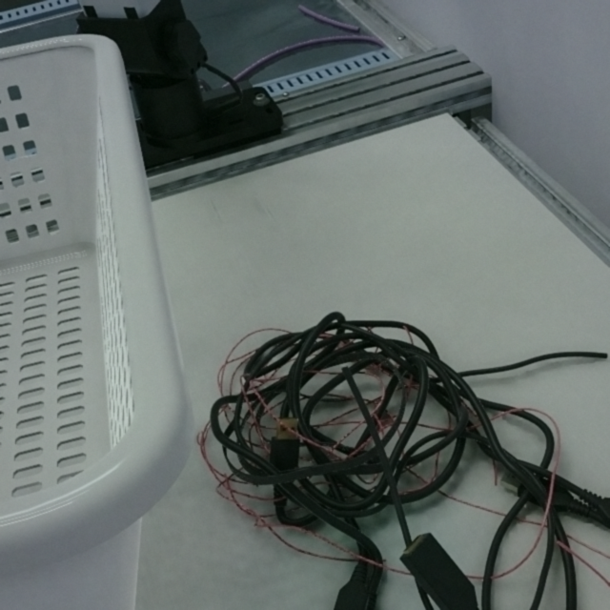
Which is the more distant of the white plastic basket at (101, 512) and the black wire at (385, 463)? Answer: black wire
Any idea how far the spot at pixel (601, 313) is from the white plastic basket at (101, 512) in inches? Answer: 21.4
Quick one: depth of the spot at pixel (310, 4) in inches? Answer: 45.9
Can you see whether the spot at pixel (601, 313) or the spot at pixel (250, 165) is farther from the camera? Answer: spot at pixel (250, 165)
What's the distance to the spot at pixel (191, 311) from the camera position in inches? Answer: 28.6
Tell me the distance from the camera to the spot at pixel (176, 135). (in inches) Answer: 34.7
